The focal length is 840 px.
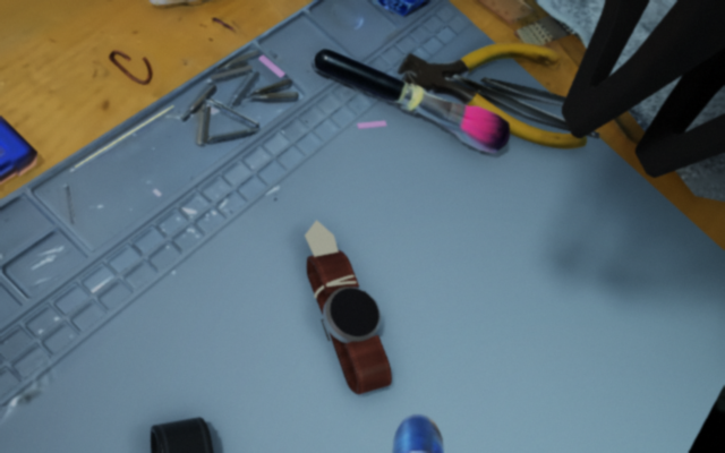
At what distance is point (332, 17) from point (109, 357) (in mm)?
252

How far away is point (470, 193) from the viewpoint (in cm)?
48.1

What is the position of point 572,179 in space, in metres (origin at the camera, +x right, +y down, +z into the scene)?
(0.128, -0.029, 0.515)

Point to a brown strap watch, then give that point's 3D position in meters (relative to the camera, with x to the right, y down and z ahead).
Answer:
[365, 365], at (0.001, 0.064, 0.390)

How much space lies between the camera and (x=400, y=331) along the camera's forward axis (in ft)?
1.38

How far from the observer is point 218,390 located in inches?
14.76

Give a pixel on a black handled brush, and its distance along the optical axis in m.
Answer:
(485, 124), 0.482 m

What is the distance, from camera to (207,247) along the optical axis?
1.334 feet

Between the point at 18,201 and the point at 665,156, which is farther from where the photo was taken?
the point at 18,201

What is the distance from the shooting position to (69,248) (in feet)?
1.26

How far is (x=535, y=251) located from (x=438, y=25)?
16.4 centimetres

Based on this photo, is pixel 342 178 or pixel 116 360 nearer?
pixel 116 360

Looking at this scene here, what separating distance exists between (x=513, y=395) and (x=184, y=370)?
166 millimetres

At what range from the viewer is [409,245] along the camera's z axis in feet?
1.47

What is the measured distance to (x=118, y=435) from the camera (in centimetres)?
35.1

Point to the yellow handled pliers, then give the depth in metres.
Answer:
(417, 75), 0.501 metres

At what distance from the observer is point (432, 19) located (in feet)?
1.77

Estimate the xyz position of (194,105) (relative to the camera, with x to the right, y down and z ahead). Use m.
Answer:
(-0.088, -0.063, 0.441)

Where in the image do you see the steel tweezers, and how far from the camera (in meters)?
(512, 104), 0.519 meters

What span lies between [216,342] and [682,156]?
21.9 cm

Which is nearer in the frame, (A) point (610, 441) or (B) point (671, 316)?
(A) point (610, 441)
